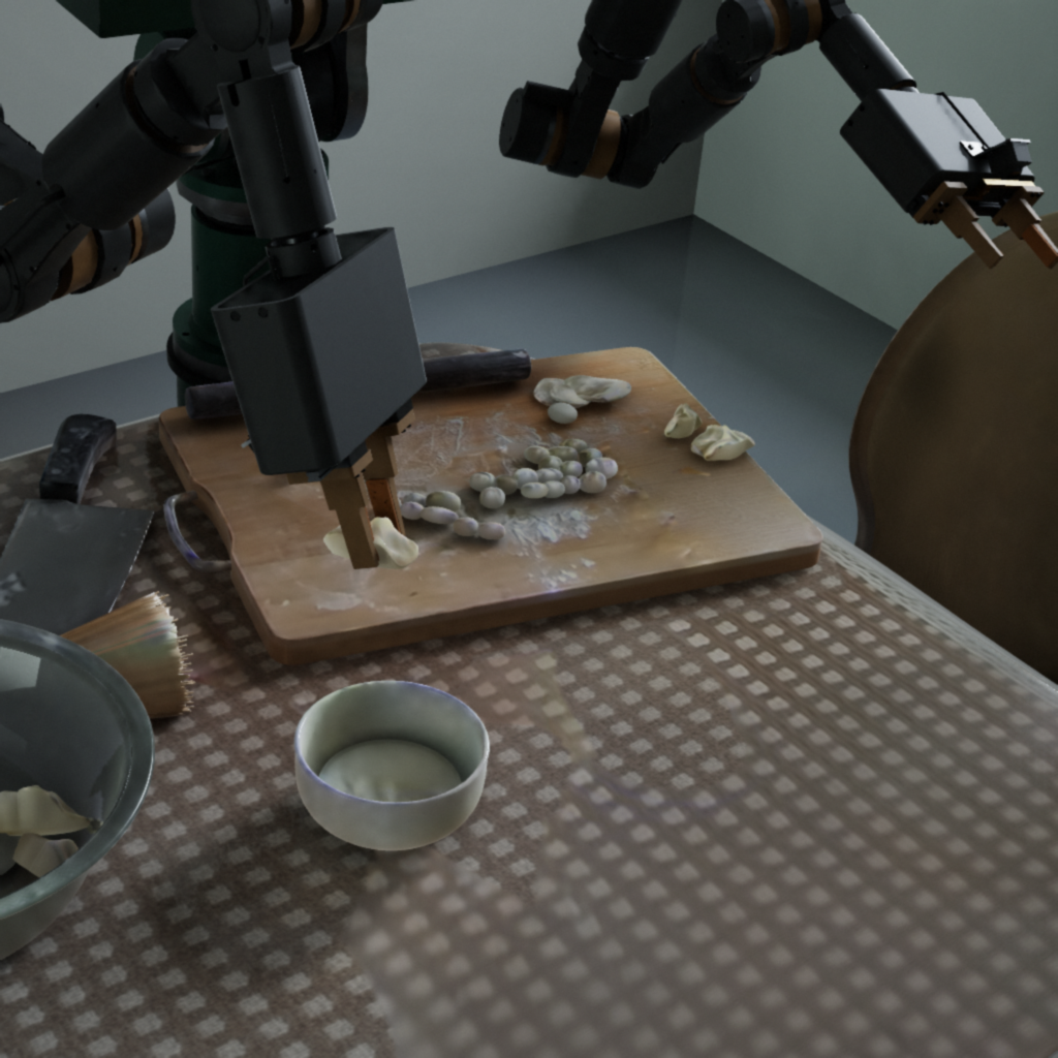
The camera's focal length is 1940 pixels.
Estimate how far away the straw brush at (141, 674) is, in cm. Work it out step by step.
True size ≈ 7.0 cm
Opposite edges: (112, 610), (162, 718)
Size in the image = √((162 - 112)² + (718 - 610)²) = 119 px
Depth = focal length × true size / size in the image = 1940 × 7.0 / 119 = 114.1 cm
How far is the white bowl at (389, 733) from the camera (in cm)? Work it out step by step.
True size ≈ 10.4 cm
Opposite edges: (295, 765), (486, 765)
Size in the image = 486 - 295 = 191 px
Depth = focal length × true size / size in the image = 1940 × 10.4 / 191 = 105.6 cm
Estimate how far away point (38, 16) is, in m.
2.635
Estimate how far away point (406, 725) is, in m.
1.126
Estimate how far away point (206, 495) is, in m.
1.328
